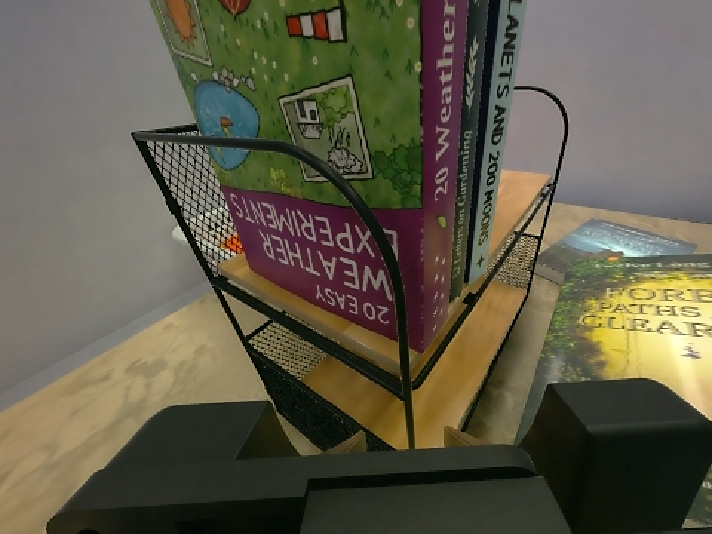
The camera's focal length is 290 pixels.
Checking the surface at x=195, y=374 against the wooden shelf at pixel x=401, y=414, the one with less depth is the wooden shelf at pixel x=401, y=414.
Subtracting the depth of the surface at x=389, y=258 from that of the surface at x=549, y=168 gives 54.6 centimetres.
Measured in 3D, the distance from the wooden shelf at pixel x=401, y=414 to the surface at x=549, y=168 is 67.9 centimetres.
The surface at x=469, y=135 sits 10.1 centimetres from the camera.
Of the surface at x=419, y=144 and the surface at x=525, y=45, nearest the camera position is the surface at x=419, y=144.
